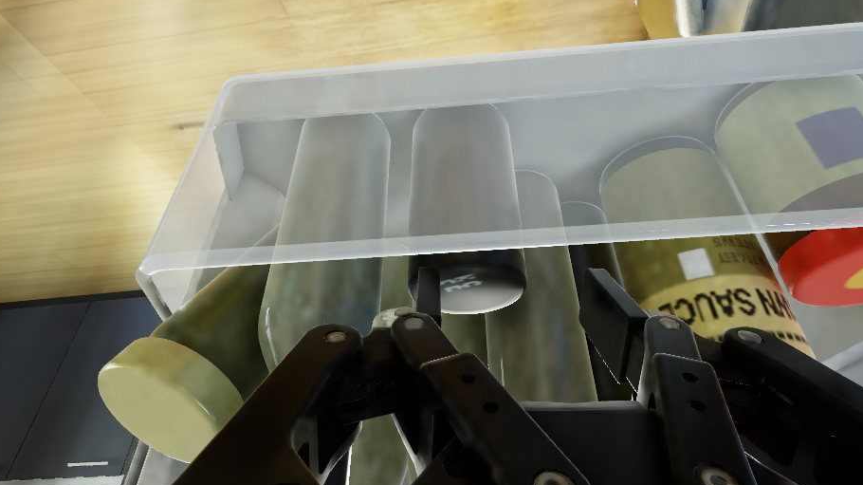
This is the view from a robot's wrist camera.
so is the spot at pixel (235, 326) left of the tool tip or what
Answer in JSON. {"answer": true}
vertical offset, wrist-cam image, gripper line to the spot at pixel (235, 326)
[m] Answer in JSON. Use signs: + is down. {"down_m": 0.015}
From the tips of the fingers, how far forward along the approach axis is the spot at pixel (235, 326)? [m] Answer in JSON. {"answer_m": 0.007}
